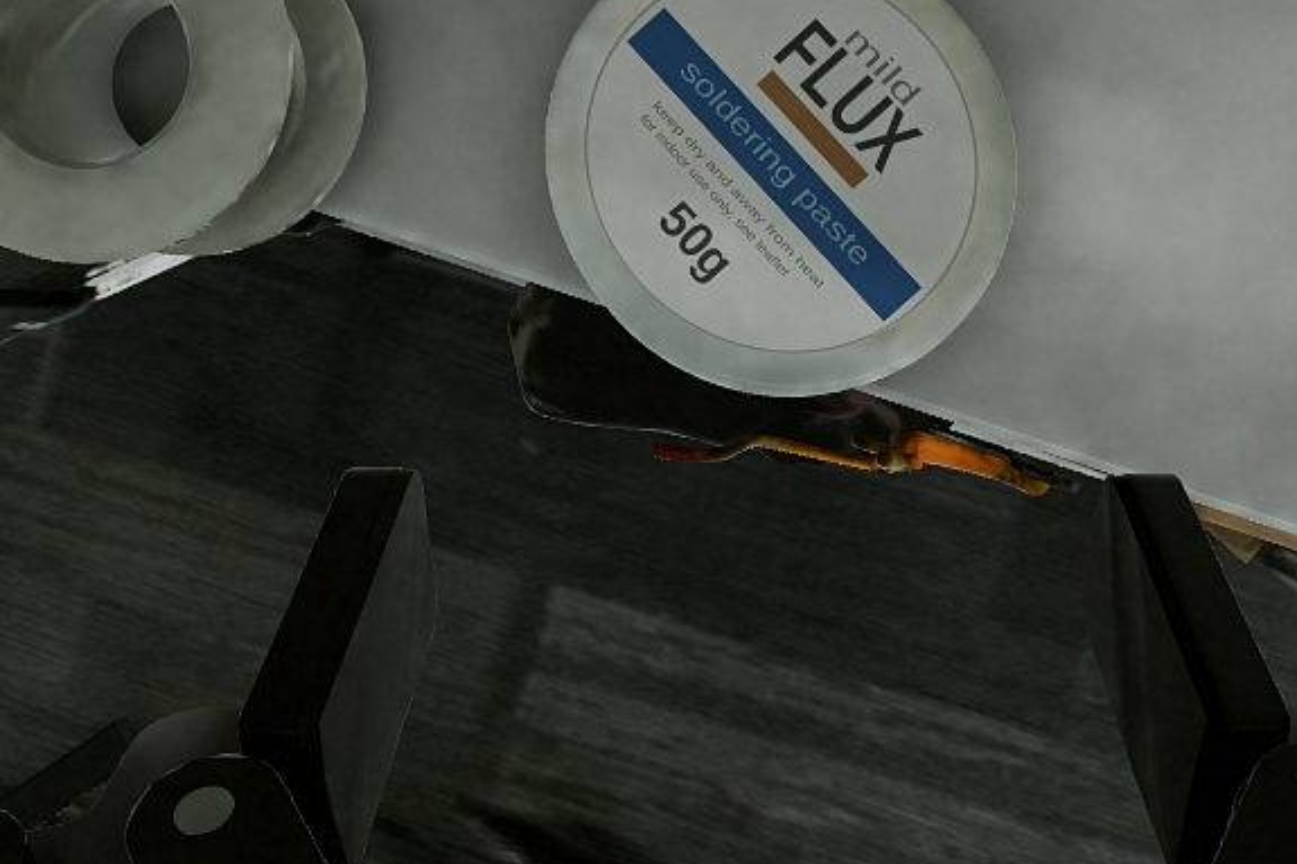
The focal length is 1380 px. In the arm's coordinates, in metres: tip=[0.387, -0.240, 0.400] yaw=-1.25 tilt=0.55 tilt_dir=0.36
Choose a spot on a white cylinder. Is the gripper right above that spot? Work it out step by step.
White cylinder: at (727, 140)
Where the gripper would land: (751, 366)
Offset right in the image ≈ -0.003 m
Offset up in the image ≈ 0.041 m
Image right, in the arm's axes = (cos(yaw), sin(yaw)) = (cos(-1.25), sin(-1.25)) = (0.315, -0.949)
Image up, in the arm's axes = (-sin(yaw), cos(yaw)) = (0.949, 0.315)
Move = offset right × image right + offset up × image up = -0.003 × (0.315, -0.949) + 0.041 × (0.949, 0.315) = (0.038, 0.016) m
Target = tip + move = (0.387, -0.240) + (0.038, 0.016) = (0.425, -0.224) m
Length of the move = √(0.038² + 0.016²) = 0.041 m
Lined up (within 0.02 m)? 0.041 ≥ 0.02, so no
